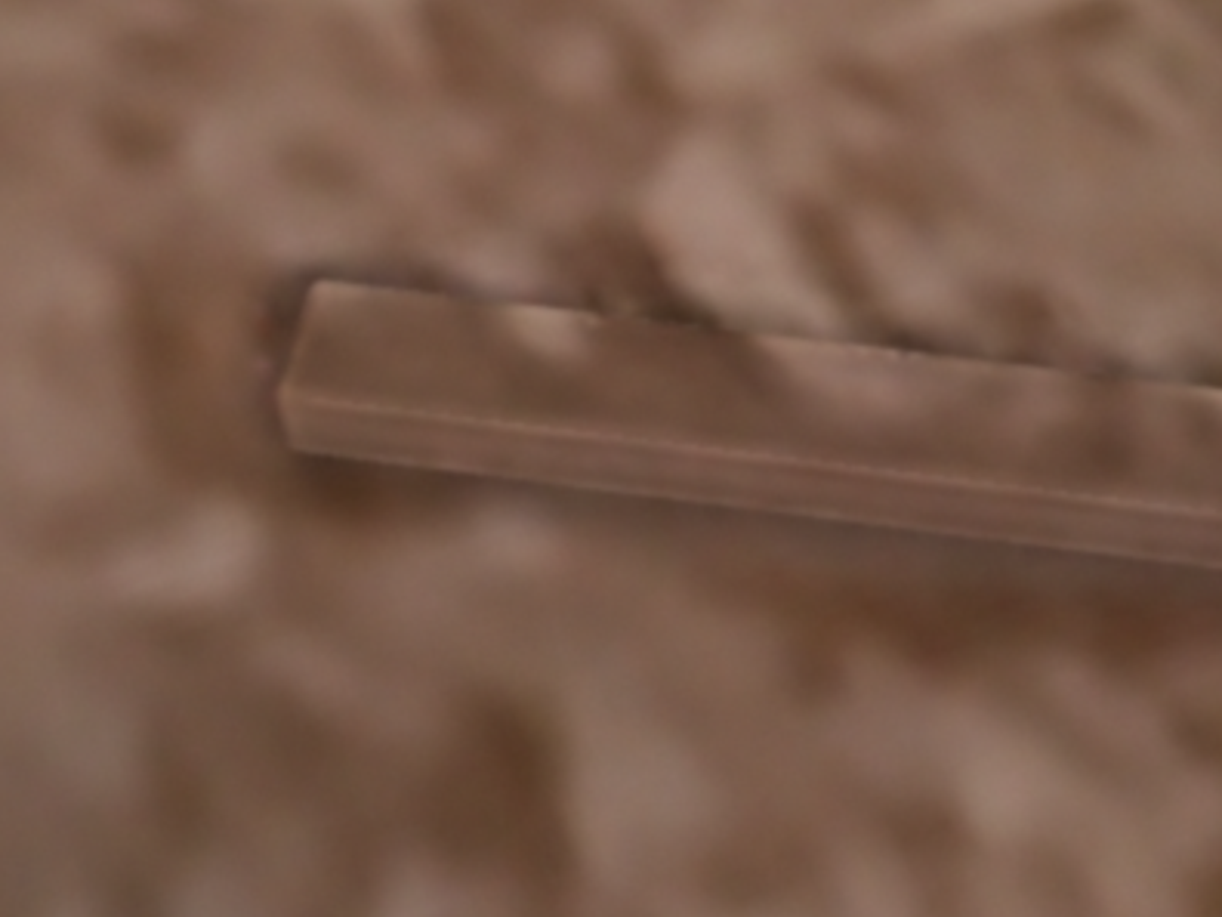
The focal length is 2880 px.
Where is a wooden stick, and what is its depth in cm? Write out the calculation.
Pixel: (837, 464)
Opposite edges: (901, 527), (923, 352)
Span in the image = sqrt((923 - 901)^2 + (527 - 352)^2) = 176 px
Physical span: about 1.0 cm
Depth = focal length * physical span / span in the image = 2880 * 1.0 / 176 = 16.4 cm
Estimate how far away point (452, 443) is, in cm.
16.3
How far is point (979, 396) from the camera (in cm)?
16.2
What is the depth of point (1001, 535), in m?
0.162
